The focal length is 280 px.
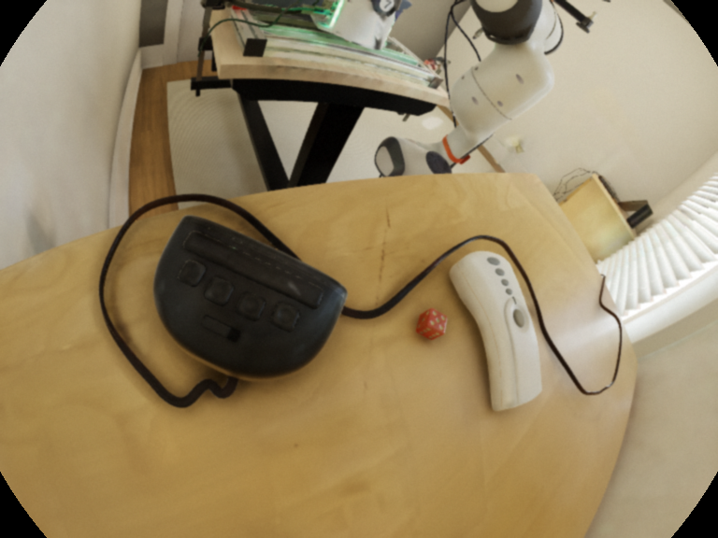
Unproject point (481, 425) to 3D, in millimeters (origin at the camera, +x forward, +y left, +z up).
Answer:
(173, -89, -115)

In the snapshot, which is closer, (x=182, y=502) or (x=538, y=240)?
(x=182, y=502)

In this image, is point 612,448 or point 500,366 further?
point 612,448

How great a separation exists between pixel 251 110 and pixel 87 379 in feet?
4.768

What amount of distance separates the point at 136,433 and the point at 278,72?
0.554m

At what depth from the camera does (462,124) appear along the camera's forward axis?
41.8 centimetres

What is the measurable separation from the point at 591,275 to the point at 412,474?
0.484m

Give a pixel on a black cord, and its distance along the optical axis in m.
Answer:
(219, 391), 0.120 m

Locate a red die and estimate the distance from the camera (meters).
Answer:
(434,321), 0.181 meters

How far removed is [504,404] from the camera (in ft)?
0.561

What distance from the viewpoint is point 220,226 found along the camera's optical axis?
12.4cm

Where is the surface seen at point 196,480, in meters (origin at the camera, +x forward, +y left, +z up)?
(0.096, 0.080, -0.104)

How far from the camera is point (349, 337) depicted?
16.9 cm

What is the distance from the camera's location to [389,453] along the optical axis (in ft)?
0.465

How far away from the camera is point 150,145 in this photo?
101.5 centimetres

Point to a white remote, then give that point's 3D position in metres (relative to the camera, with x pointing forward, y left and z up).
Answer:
(521, 363), at (0.174, -0.117, -0.068)

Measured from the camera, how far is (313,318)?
0.123 m

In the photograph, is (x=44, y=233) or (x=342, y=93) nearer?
(x=44, y=233)

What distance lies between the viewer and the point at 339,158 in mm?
1449

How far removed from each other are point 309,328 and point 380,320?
2.82 inches
